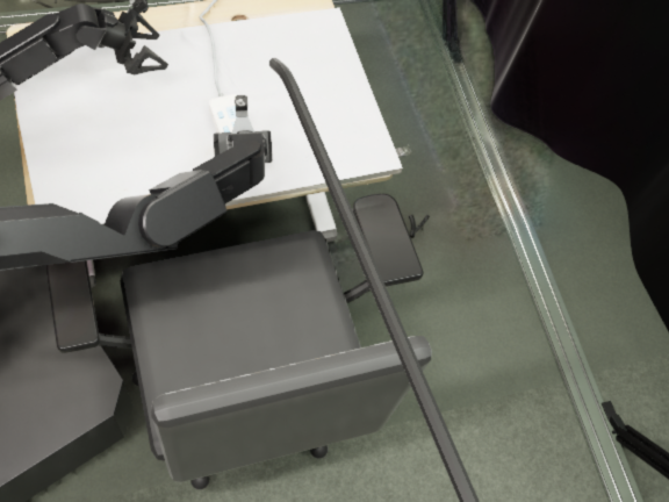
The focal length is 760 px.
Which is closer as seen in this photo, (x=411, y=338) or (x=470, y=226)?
(x=411, y=338)

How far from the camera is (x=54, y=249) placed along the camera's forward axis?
1115mm

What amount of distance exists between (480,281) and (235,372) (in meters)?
0.967

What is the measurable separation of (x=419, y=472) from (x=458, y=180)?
95.5 cm

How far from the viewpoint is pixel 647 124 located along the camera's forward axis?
230.1 centimetres

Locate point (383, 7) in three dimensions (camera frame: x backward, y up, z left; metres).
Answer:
(-2.813, 0.900, -0.182)

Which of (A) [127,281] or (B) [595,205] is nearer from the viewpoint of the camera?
(A) [127,281]

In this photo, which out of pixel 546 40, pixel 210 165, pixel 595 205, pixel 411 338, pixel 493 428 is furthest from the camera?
pixel 595 205

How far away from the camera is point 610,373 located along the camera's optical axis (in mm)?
2238

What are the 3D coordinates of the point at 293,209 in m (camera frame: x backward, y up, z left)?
(-2.358, 0.128, 0.129)

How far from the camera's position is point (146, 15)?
183.9 centimetres

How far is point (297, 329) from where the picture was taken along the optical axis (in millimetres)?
1701

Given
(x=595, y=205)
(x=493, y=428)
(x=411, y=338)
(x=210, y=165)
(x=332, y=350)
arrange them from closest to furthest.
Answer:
1. (x=411, y=338)
2. (x=210, y=165)
3. (x=332, y=350)
4. (x=493, y=428)
5. (x=595, y=205)

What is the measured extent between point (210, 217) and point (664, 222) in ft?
5.033

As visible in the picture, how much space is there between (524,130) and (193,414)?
1855 millimetres

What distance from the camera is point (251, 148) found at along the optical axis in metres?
1.405

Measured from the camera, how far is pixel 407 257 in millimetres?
1680

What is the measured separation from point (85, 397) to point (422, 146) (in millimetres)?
1359

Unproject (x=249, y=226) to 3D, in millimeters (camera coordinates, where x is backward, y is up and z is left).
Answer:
(-2311, 76, 261)

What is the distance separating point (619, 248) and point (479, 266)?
475 mm

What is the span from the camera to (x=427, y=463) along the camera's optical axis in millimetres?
2044

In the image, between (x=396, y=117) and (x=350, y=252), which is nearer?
(x=350, y=252)

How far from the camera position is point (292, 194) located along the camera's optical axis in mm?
1655
